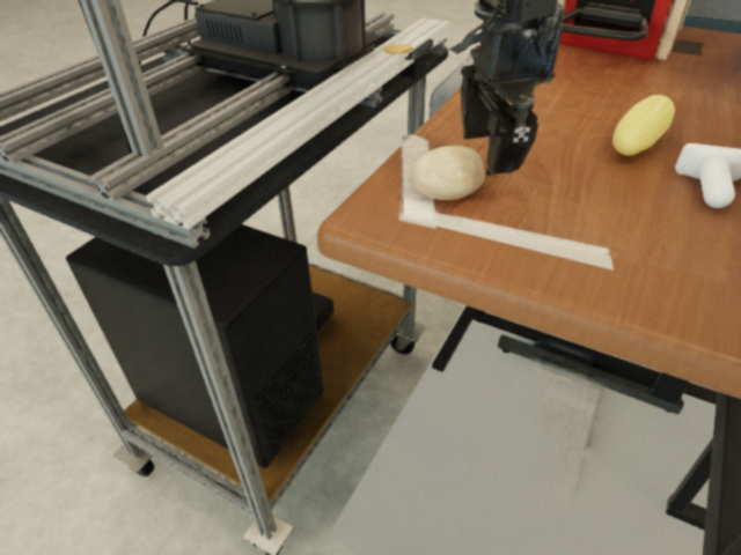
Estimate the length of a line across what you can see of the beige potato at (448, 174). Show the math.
Real span ~ 4.3 cm
Edge pixels: (448, 145), (448, 200)
Span in the image = 200 - 145 = 55 px
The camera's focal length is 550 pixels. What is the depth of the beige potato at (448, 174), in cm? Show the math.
Distance = focal length * real span / span in the image = 550 * 4.3 / 55 = 43.0 cm
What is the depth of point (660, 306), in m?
0.33
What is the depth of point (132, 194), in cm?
44.8
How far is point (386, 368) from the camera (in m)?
1.14
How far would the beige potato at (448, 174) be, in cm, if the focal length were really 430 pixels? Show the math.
Distance = focal length * real span / span in the image = 430 * 4.3 / 55 = 33.6 cm
